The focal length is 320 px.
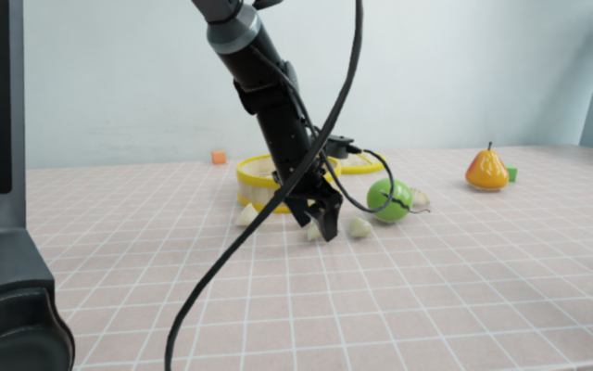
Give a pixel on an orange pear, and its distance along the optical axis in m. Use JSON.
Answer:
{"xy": [489, 167], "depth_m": 0.658}

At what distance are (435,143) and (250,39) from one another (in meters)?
0.904

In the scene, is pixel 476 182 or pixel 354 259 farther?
pixel 476 182

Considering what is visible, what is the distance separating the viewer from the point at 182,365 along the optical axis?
28.3 centimetres

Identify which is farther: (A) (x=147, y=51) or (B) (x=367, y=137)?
(B) (x=367, y=137)

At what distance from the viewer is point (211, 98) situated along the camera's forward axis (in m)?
0.938

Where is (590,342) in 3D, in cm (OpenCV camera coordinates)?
(27.2, 14.5, 29.7)

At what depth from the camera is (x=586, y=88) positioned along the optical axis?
1.051 metres

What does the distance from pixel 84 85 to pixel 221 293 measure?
32.50 inches

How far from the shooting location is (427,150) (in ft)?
3.376

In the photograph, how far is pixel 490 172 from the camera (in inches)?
25.77

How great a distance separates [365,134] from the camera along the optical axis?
102.2 centimetres

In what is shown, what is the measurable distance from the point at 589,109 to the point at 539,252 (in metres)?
0.943

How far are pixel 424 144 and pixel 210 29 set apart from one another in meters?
0.902

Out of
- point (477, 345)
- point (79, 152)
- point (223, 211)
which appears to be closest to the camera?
point (477, 345)

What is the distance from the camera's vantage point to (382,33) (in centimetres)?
93.0

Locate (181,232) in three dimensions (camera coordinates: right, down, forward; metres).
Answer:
(-0.190, 0.077, 0.528)

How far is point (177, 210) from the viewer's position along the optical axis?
0.618 metres
